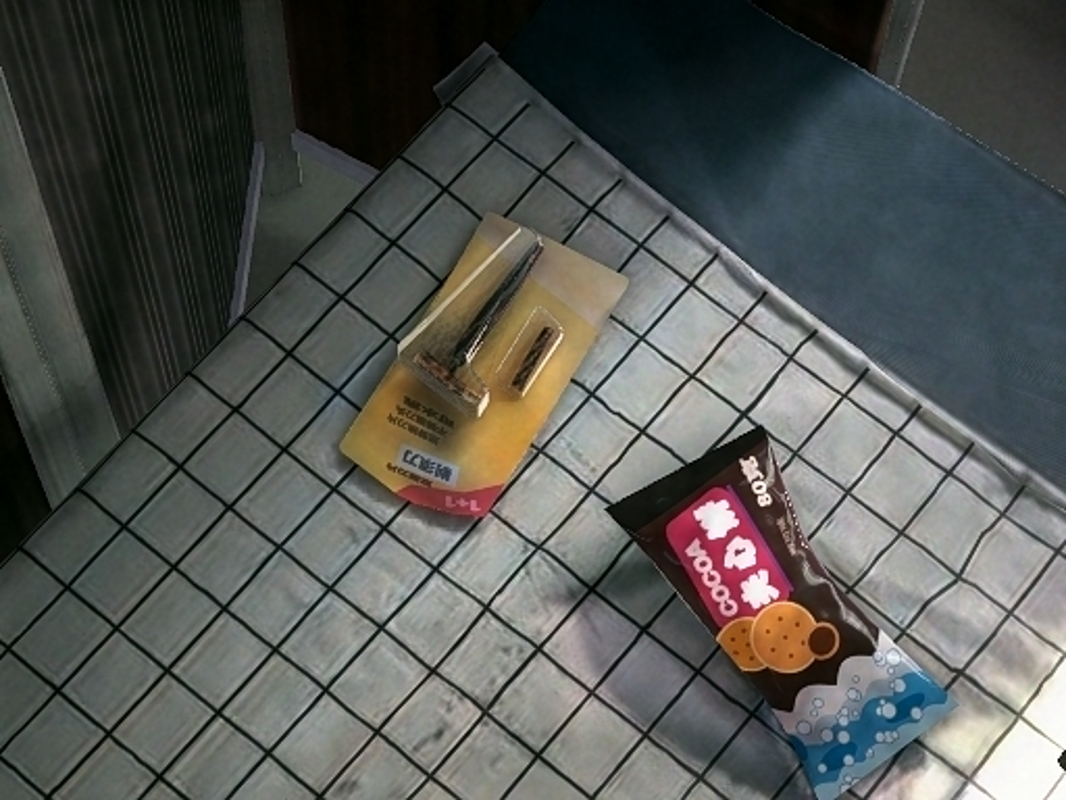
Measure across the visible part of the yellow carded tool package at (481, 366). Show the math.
Actual size ≈ 9.3 cm
Edges: (416, 326), (551, 410)
Apparent size = √((551 − 416)² + (410 − 326)²) = 159 px
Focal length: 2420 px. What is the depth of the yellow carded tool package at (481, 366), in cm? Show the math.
Depth = focal length × actual size / apparent size = 2420 × 9.3 / 159 = 141.5 cm
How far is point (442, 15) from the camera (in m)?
1.933
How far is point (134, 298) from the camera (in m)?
1.659
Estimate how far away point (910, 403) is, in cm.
143.2
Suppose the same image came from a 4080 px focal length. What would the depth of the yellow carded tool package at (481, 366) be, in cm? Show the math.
Depth = focal length × actual size / apparent size = 4080 × 9.3 / 159 = 238.6 cm
